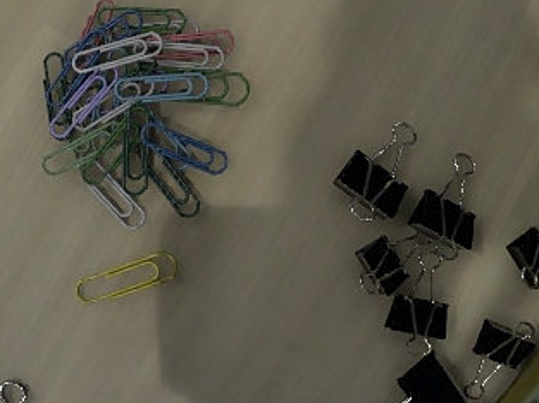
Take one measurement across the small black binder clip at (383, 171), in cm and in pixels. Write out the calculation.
Physical span ~ 2.4 cm
Edge pixels: (356, 151), (407, 189)
Apparent span = sqrt((407 - 356)**2 + (189 - 151)**2) = 64 px
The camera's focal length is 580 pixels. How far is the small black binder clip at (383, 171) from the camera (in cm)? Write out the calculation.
Depth = focal length * physical span / apparent span = 580 * 2.4 / 64 = 21.8 cm
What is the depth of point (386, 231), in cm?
21.3
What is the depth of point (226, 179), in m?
0.215
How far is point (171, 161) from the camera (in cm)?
21.5
